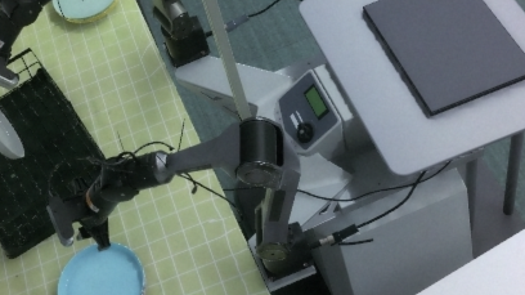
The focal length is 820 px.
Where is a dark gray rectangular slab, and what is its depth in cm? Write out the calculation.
Pixel: (456, 62)
Edge pixels: (401, 71), (492, 12)
Size in pixels = √((492 - 401)² + (71 - 12)²) = 108 px
Actual size ≈ 23.9 cm
Distance from the camera = focal length · actual size / size in pixels = 820 · 23.9 / 108 = 181.5 cm
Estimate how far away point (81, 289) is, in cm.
169.0
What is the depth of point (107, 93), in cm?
198.8
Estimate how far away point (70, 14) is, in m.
2.147
